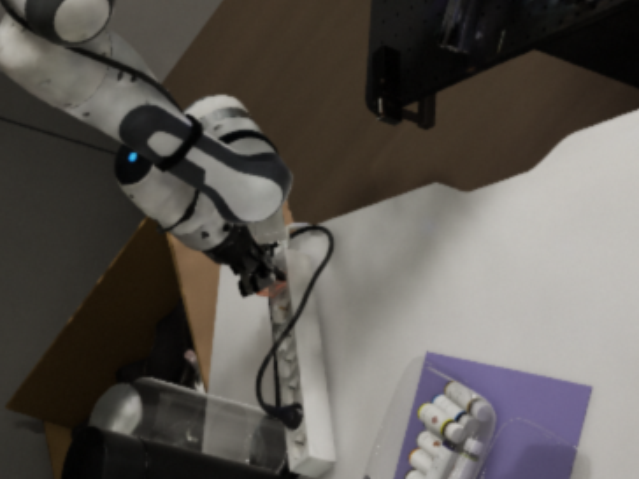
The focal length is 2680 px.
What is the depth value of the white power strip at 302,362? Roughly is fine.
3.5m
So is the clear box at 522,472 further from the camera than 8m, would you say? (yes/no)
no
Depth to pixel 629,209, please. Roughly is fine.
3.0m
